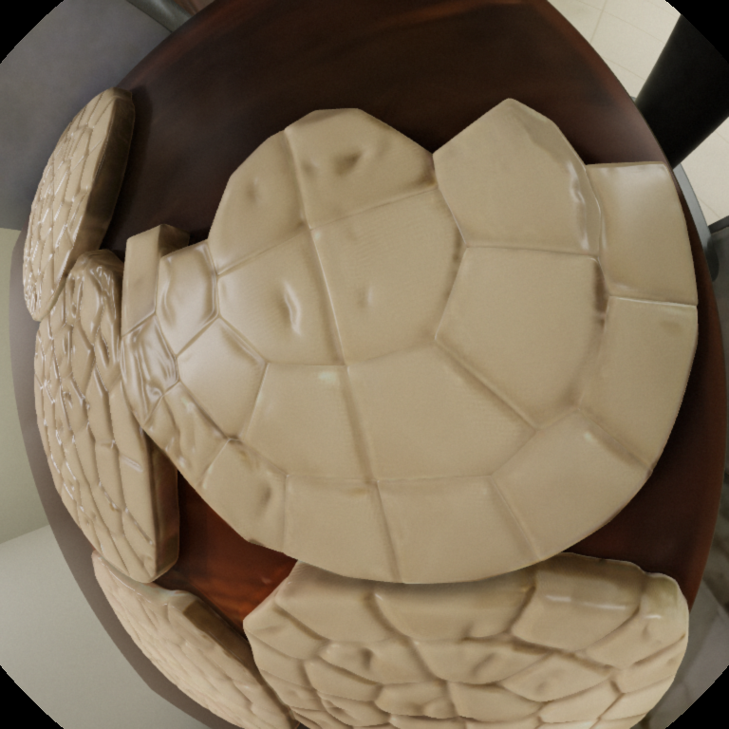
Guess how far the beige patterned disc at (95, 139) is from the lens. About 160 millimeters
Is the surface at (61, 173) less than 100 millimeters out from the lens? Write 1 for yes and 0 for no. 0
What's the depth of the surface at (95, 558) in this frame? About 218 millimeters
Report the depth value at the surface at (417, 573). About 103 millimeters
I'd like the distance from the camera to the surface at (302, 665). About 132 millimeters
